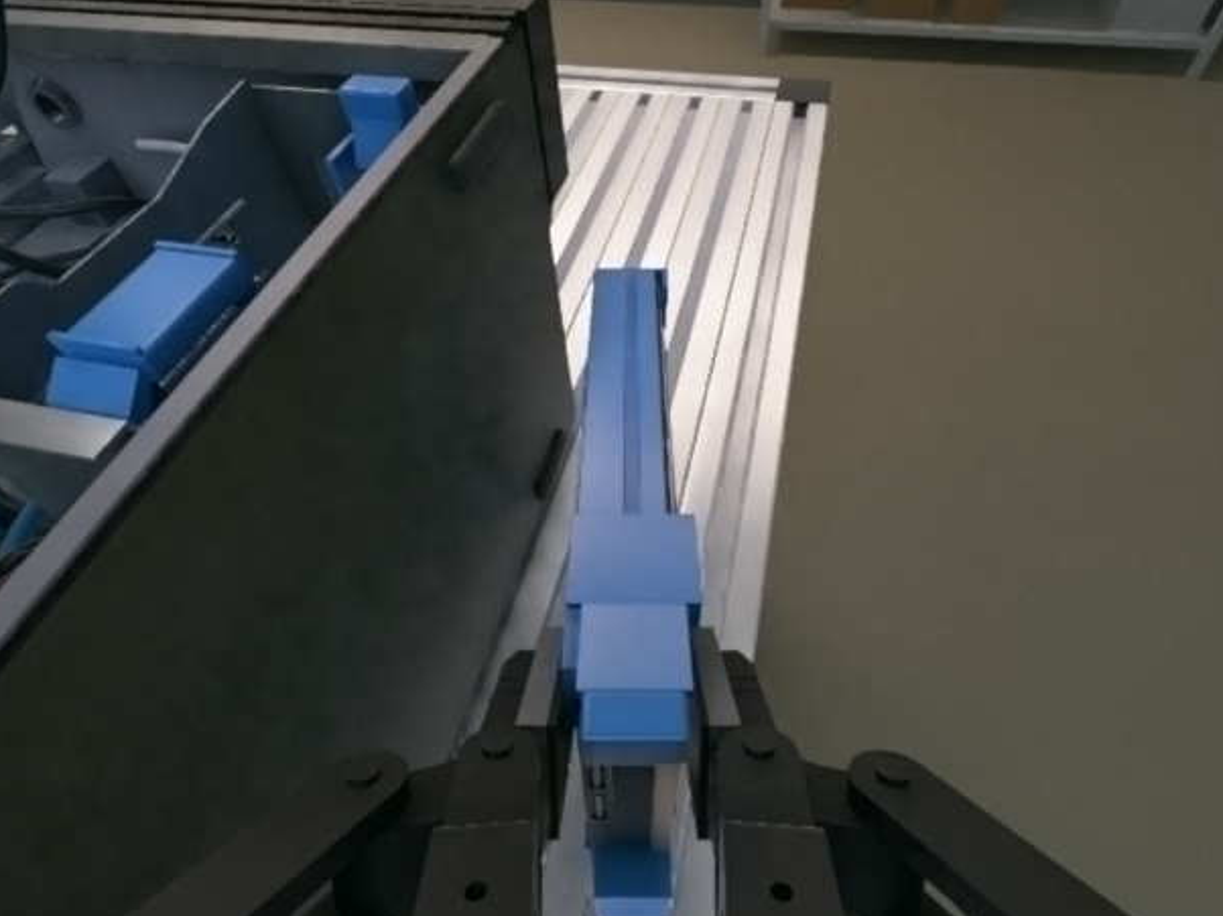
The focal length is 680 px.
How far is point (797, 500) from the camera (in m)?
1.272
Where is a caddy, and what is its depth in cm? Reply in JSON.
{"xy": [129, 346], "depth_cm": 11.1}
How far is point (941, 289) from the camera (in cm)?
162.7
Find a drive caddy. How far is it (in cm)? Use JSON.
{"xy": [640, 728], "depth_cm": 10.5}
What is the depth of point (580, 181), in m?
0.459
